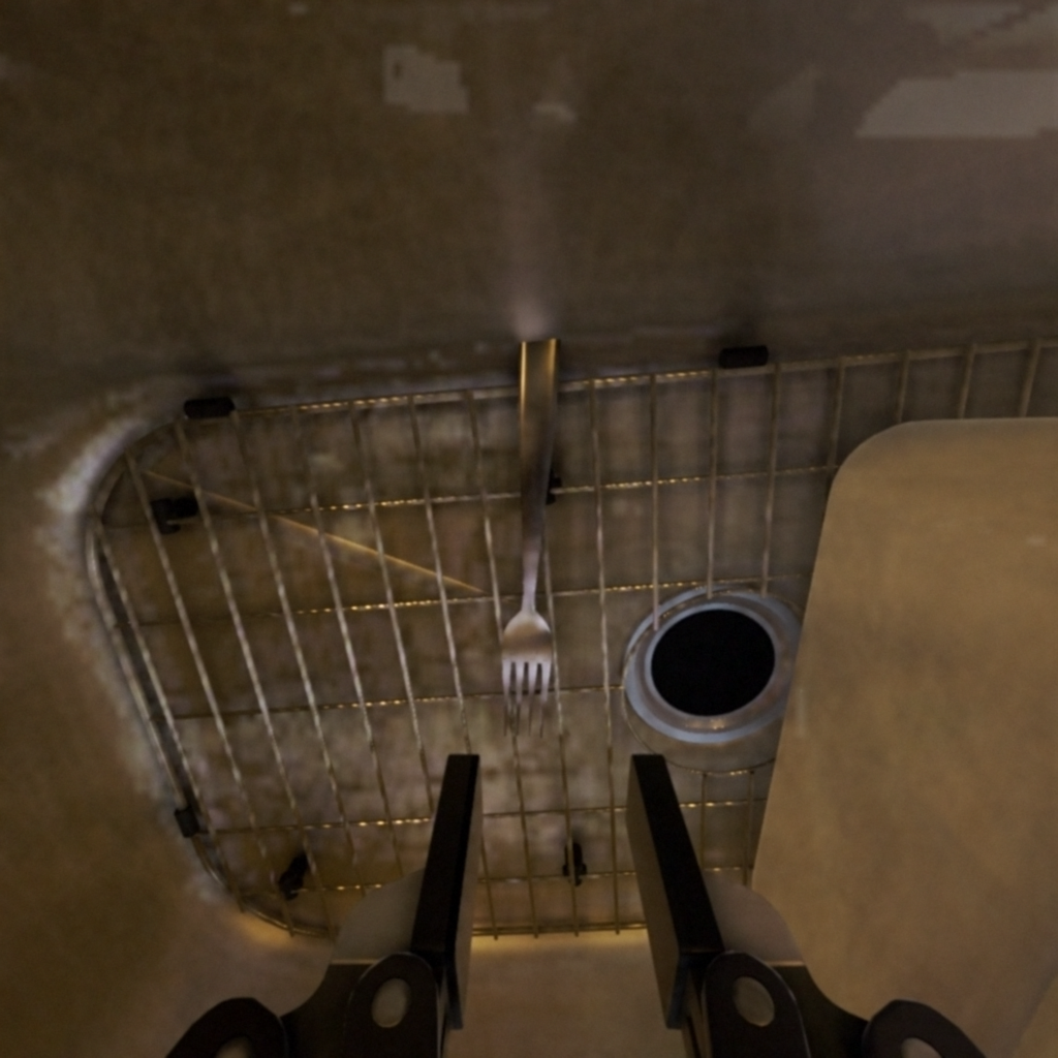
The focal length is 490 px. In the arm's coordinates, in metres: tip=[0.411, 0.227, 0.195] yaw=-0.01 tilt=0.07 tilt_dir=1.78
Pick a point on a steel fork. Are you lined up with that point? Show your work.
Steel fork: pixel (536, 432)
Going straight down, the gripper lands at: (544, 560)
Gap right in the image ≈ -0.005 m
Gap up in the image ≈ 0.064 m
Image right, in the arm's axes = (cos(yaw), sin(yaw)) = (cos(-0.01), sin(-0.01)) = (1.000, -0.010)
Image up, in the arm's axes = (-sin(yaw), cos(yaw)) = (0.010, 1.000)
Move = gap right · image right + gap up · image up = -0.005 · (1.000, -0.010) + 0.064 · (0.010, 1.000) = (-0.004, 0.064) m
New position = tip + move = (0.411, 0.227) + (-0.004, 0.064) = (0.407, 0.291) m
Length of the move = √((-0.004)² + 0.064²) = 0.064 m
Lined up (within 0.02 m)? 0.064 ≥ 0.02, so no
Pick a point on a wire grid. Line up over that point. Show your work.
Wire grid: pixel (168, 511)
Going straight down, the gripper lands at: (544, 560)
Gap right in the image ≈ -0.185 m
Gap up in the image ≈ 0.024 m
Image right, in the arm's axes = (cos(yaw), sin(yaw)) = (cos(-0.01), sin(-0.01)) = (1.000, -0.010)
Image up, in the arm's axes = (-sin(yaw), cos(yaw)) = (0.010, 1.000)
Move = gap right · image right + gap up · image up = -0.185 · (1.000, -0.010) + 0.024 · (0.010, 1.000) = (-0.185, 0.026) m
New position = tip + move = (0.411, 0.227) + (-0.185, 0.026) = (0.226, 0.253) m
Length of the move = √((-0.185)² + 0.026²) = 0.187 m
Lined up before the move (within 0.02 m)? 0.187 ≥ 0.02, so no
